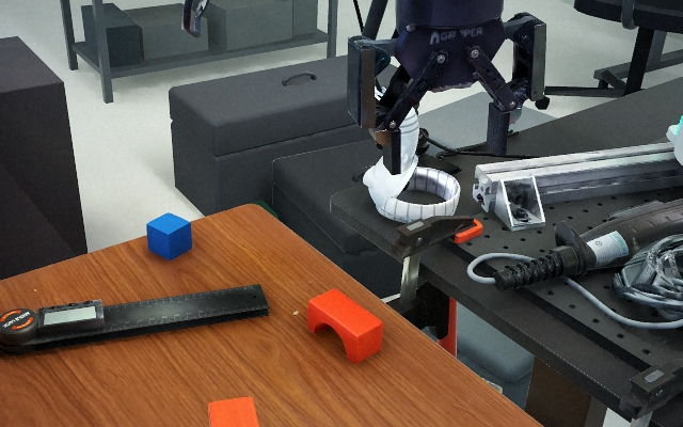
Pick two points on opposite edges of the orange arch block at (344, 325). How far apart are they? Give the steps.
True size ≈ 6.8 cm
Opposite edges: (311, 299), (378, 351)
Size in pixels = √((378 − 311)² + (351 − 299)²) = 85 px
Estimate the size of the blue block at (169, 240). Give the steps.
True size ≈ 4.6 cm
Opposite edges: (167, 213), (171, 260)
Size in pixels = √((171 − 167)² + (260 − 213)²) = 47 px
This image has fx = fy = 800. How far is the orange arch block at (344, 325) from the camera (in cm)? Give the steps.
Distance from the camera = focal length × true size / size in pixels = 800 × 6.8 / 85 = 64.0 cm
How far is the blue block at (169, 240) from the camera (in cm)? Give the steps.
Distance from the camera = focal length × true size / size in pixels = 800 × 4.6 / 47 = 78.3 cm
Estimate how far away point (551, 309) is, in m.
0.718
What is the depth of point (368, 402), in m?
0.592
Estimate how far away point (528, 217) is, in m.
0.836
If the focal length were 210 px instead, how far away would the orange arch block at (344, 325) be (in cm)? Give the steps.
Distance from the camera = focal length × true size / size in pixels = 210 × 6.8 / 85 = 16.8 cm
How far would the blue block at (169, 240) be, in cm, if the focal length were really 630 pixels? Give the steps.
Distance from the camera = focal length × true size / size in pixels = 630 × 4.6 / 47 = 61.7 cm
